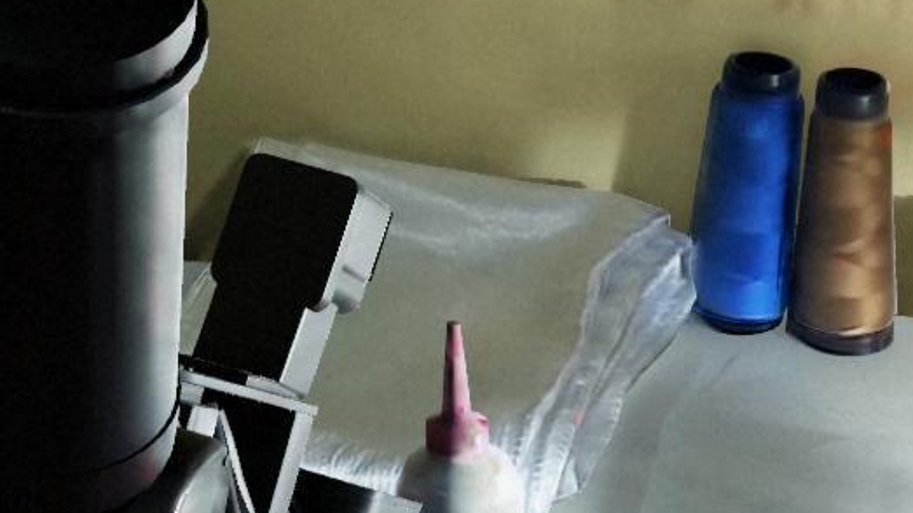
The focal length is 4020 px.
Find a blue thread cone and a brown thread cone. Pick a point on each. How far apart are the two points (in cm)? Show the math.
Blue thread cone: at (751, 126), depth ≈ 184.6 cm
Brown thread cone: at (835, 250), depth ≈ 185.0 cm
Gap in the image plane ≈ 6.9 cm
Depth gap = 185.0 − 184.6 = 0.4 cm
Total distance = √(gap in the image plane² + depth gap²) = √(6.9² + 0.4²) = 6.9 cm
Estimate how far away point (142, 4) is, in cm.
108.6
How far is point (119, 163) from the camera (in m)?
1.094
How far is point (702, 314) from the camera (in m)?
1.895
